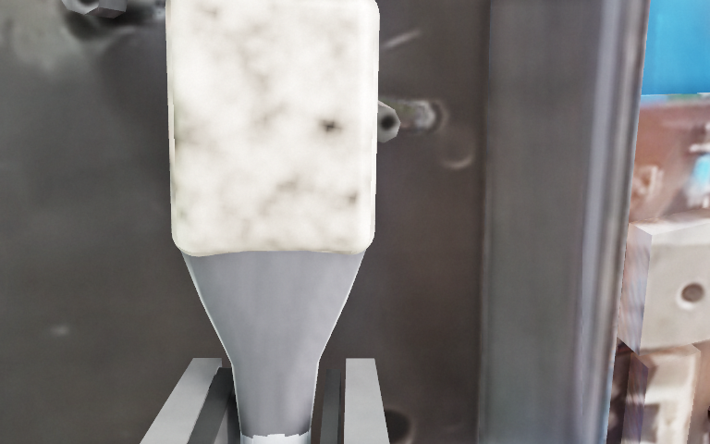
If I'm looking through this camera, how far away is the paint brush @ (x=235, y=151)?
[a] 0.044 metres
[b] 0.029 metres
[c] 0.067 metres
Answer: c
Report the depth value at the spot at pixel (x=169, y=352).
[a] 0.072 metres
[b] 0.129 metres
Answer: b
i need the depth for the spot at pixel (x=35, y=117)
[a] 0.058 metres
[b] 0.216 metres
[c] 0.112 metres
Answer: c
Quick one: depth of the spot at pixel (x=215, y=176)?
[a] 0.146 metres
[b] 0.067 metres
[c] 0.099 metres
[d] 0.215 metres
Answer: b
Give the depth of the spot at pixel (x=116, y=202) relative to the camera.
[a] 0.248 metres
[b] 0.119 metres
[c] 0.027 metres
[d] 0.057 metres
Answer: b
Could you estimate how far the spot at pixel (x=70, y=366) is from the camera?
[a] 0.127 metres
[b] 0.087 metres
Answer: a
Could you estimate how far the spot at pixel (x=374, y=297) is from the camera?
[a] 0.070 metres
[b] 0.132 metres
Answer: b
